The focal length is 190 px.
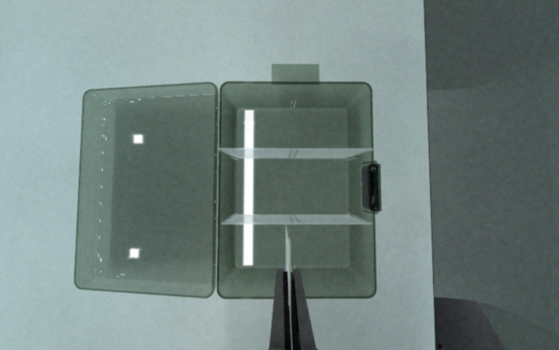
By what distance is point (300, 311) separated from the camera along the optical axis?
0.095 metres

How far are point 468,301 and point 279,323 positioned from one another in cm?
75.5

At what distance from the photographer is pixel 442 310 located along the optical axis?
0.531 m

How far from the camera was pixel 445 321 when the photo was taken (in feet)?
1.737

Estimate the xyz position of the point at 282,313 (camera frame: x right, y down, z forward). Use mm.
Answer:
(2, 69, 94)

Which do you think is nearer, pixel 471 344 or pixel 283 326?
pixel 283 326

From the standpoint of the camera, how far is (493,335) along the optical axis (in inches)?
20.80

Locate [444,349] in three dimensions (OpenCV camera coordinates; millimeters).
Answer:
(464, 491, 526)

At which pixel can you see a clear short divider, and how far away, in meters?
(289, 259), 0.100 meters

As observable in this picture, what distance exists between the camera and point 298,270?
120mm

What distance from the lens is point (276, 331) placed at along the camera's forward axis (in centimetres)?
8.6

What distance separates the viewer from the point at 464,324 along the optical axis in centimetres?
52.9

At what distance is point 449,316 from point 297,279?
0.714 m

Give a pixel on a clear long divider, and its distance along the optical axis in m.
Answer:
(324, 221), 0.141 m

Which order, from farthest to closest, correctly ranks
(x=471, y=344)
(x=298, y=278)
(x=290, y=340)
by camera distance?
(x=471, y=344) → (x=298, y=278) → (x=290, y=340)

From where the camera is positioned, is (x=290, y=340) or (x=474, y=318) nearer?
(x=290, y=340)

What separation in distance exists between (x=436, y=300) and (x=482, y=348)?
18.1cm

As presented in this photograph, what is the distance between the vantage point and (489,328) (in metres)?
0.529
